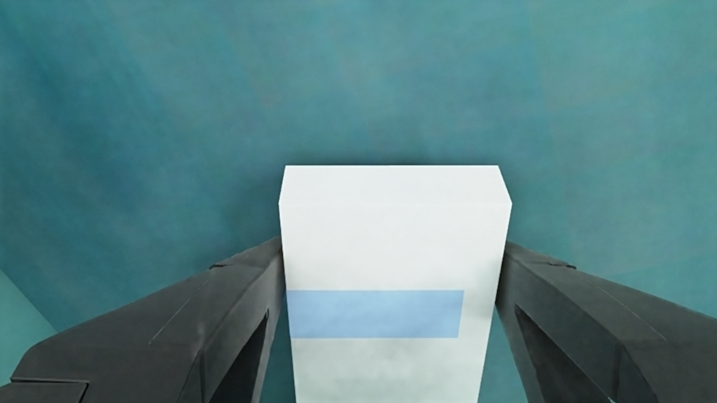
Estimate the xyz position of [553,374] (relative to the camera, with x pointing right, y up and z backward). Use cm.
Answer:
(4.2, -3.7, -13.0)

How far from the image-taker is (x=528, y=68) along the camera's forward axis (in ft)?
0.502

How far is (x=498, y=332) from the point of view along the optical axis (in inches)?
8.24

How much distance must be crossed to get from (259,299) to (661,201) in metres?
0.121

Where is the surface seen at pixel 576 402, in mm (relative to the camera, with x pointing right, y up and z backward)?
(45, -42, -126)

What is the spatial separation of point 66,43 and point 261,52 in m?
0.047

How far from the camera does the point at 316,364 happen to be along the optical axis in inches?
6.56

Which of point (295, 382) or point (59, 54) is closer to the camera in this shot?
point (59, 54)

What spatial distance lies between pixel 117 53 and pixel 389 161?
75mm

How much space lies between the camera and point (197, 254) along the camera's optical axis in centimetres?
18.8

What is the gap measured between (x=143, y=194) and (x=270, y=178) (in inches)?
1.44

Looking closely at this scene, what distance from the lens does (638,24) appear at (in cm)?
14.6

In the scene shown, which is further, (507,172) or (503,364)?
(503,364)

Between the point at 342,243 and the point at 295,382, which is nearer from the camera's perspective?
the point at 342,243

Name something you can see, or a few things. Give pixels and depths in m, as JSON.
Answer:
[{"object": "long board", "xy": [425, 315], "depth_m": 0.156}]

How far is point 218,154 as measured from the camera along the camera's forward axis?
16.8 cm

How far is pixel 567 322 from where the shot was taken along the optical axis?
112 mm

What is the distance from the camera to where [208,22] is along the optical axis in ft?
0.480
